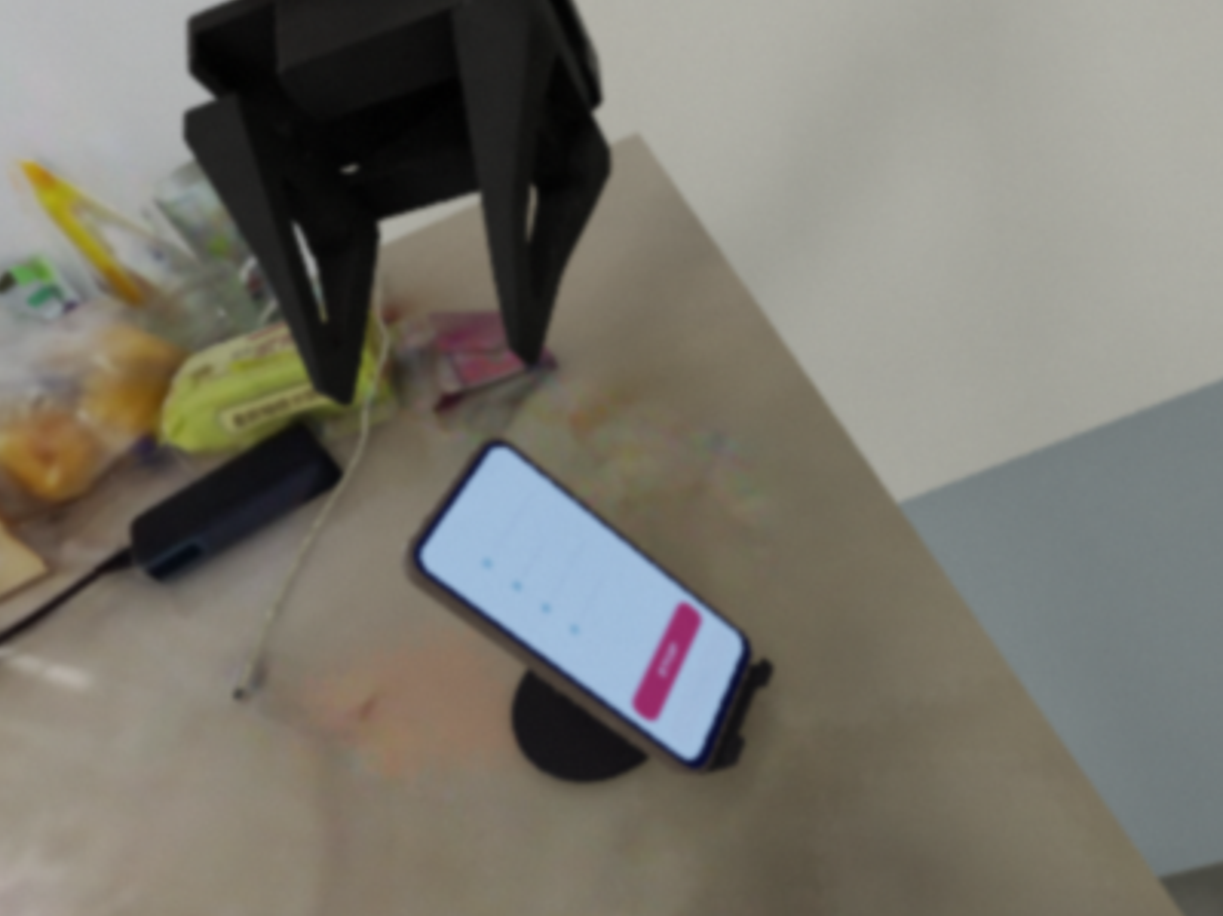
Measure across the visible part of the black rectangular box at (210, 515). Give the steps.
Actual span ≈ 19.9 cm
Edges: (110, 575), (325, 447)
Span in the image = √((325 - 110)² + (575 - 447)²) = 250 px
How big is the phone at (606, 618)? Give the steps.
Actual span ≈ 16.8 cm
Edges: (438, 496), (732, 709)
Span in the image = √((732 - 438)² + (709 - 496)²) = 363 px
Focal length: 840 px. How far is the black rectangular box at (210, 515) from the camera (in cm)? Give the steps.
Distance = focal length × actual span / span in the image = 840 × 19.9 / 250 = 66.9 cm
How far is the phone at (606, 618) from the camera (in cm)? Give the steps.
Distance = focal length × actual span / span in the image = 840 × 16.8 / 363 = 38.9 cm
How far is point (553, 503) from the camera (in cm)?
37.5
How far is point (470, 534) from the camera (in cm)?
35.0
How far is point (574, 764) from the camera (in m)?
0.428
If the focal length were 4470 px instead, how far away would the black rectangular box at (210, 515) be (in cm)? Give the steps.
Distance = focal length × actual span / span in the image = 4470 × 19.9 / 250 = 355.8 cm
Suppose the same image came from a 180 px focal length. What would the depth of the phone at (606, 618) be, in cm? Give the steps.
Distance = focal length × actual span / span in the image = 180 × 16.8 / 363 = 8.3 cm
